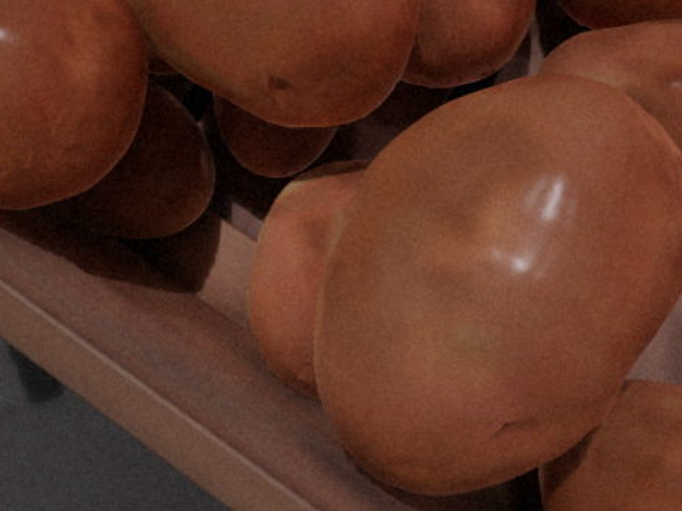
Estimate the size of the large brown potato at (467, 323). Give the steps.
True size ≈ 8.0 cm
Opposite edges: (374, 475), (613, 86)
Size in the image = √((613 − 374)² + (475 − 86)²) = 457 px
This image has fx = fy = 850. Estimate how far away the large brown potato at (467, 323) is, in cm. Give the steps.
Depth = focal length × true size ÷ size in the image = 850 × 8.0 ÷ 457 = 14.9 cm
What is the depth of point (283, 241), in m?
0.202
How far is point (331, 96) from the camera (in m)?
0.180
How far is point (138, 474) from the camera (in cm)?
61.0
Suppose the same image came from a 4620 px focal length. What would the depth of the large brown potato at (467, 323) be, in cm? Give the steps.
Depth = focal length × true size ÷ size in the image = 4620 × 8.0 ÷ 457 = 80.9 cm
